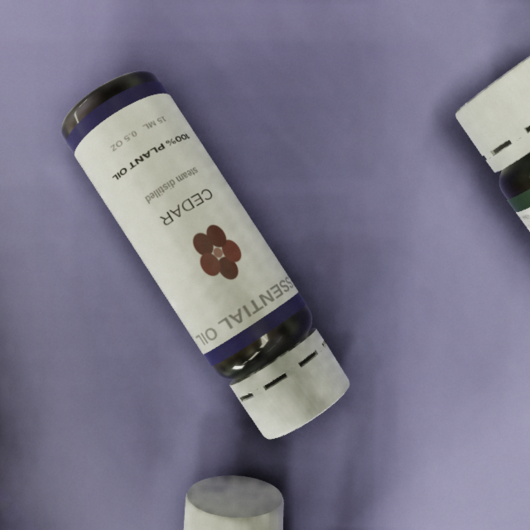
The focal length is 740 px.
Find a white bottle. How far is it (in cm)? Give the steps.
Position in the image: (156, 188)
Opposite edges: (138, 254), (233, 192)
Apparent span = √((233 − 138)² + (254 − 192)²) = 113 px
True span ≈ 2.3 cm
Distance = focal length × true span / apparent span = 740 × 2.3 / 113 = 15.1 cm
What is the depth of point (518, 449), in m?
0.157
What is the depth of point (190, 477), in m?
0.175
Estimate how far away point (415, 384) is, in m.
0.160
